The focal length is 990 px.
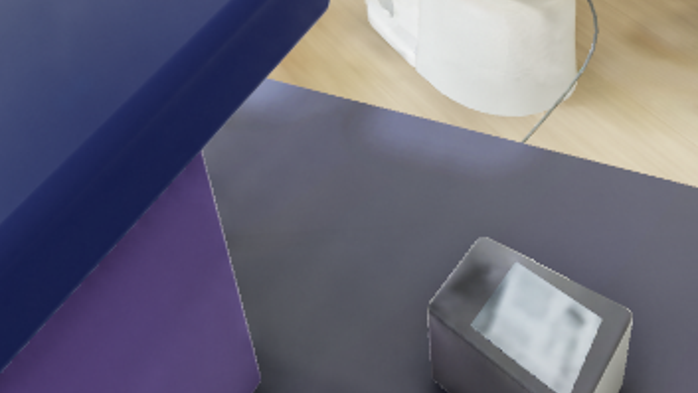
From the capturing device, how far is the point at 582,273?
14.47 inches

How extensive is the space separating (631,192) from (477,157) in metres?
0.07

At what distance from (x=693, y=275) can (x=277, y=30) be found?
192 millimetres

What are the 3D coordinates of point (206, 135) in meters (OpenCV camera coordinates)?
(-0.035, -0.015, 0.243)

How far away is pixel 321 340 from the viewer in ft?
1.16

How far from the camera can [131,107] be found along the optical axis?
0.717 feet

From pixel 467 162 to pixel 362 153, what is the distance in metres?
0.05

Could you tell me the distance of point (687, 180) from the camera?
141.9 centimetres

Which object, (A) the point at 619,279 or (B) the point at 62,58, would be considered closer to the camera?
(B) the point at 62,58

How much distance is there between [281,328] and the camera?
0.36m

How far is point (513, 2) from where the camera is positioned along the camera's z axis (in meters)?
1.41

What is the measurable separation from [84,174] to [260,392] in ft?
0.51

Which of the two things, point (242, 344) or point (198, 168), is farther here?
point (242, 344)

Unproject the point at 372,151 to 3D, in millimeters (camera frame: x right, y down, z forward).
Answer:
(10, -20, 429)

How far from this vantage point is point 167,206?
0.25 m

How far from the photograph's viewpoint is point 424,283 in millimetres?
371
